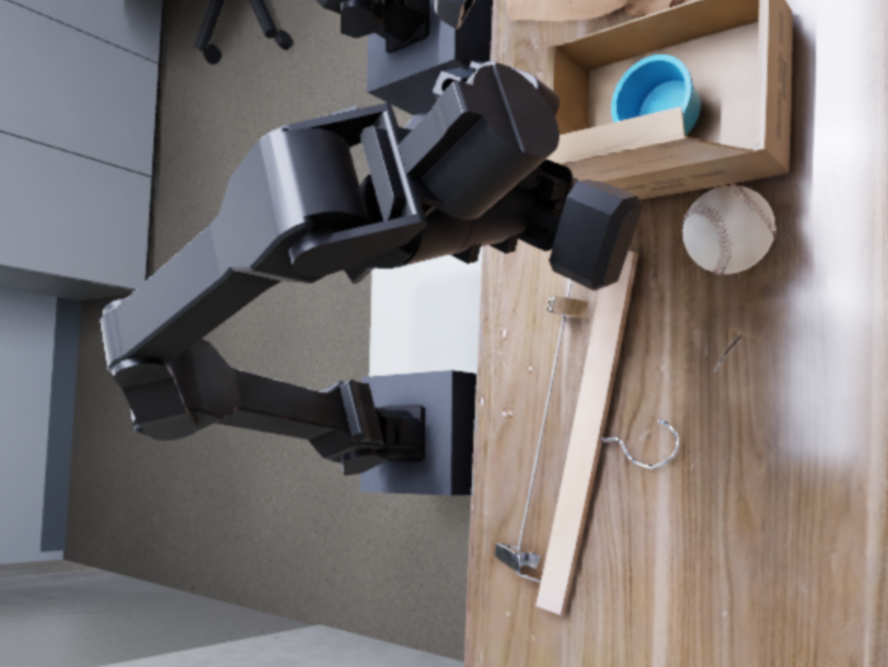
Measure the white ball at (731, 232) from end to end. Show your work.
True size ≈ 7.1 cm
Edge pixels: (698, 198), (759, 260)
Size in pixels = sqrt((759 - 698)^2 + (260 - 198)^2) = 87 px
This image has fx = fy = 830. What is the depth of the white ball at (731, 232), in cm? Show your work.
Distance = focal length * true size / size in pixels = 830 * 7.1 / 87 = 67.7 cm
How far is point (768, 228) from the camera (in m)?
0.666
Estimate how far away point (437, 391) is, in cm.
93.6
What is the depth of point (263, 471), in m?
2.448
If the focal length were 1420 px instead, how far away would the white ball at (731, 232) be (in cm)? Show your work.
Distance = focal length * true size / size in pixels = 1420 * 7.1 / 87 = 115.9 cm
